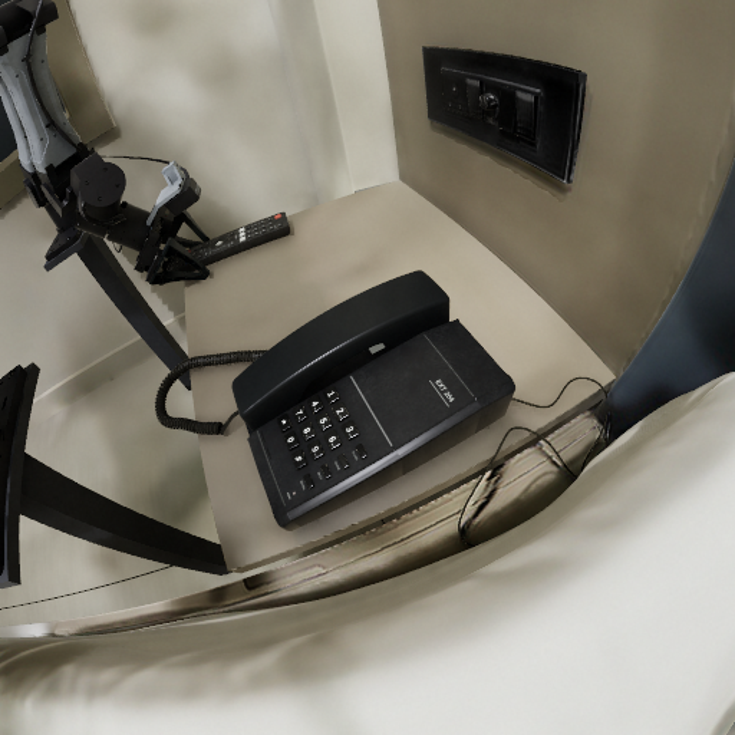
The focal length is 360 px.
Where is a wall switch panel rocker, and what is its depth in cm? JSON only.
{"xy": [508, 112], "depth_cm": 24.5}
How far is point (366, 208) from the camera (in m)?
0.499
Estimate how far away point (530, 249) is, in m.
0.335
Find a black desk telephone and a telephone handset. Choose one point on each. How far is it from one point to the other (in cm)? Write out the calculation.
Black desk telephone: at (421, 409), depth ≈ 24.4 cm
Telephone handset: at (329, 342), depth ≈ 26.4 cm
Gap across the image ≈ 8.0 cm
Depth gap = 26.4 − 24.4 = 2.0 cm
Distance = √(gap across the image² + depth gap²) = √(8.0² + 2.0²) = 8.2 cm
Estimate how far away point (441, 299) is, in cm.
27.5
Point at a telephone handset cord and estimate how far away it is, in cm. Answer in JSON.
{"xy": [208, 429], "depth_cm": 29.9}
